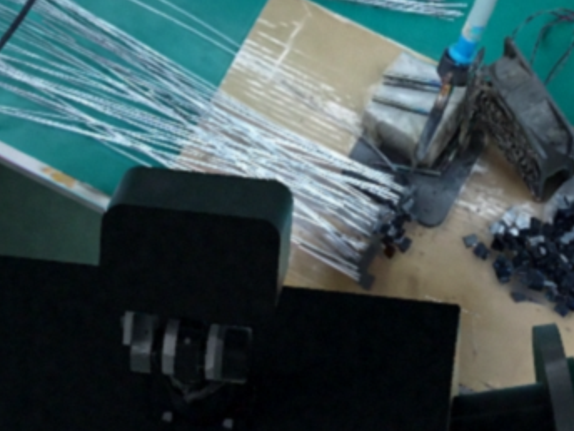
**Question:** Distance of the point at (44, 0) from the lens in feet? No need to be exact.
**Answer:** 10 ft.

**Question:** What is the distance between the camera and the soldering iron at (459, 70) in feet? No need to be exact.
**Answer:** 9 ft.

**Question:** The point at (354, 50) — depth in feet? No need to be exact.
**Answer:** 10 ft.

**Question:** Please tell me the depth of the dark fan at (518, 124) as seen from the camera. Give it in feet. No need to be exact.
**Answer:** 10 ft.

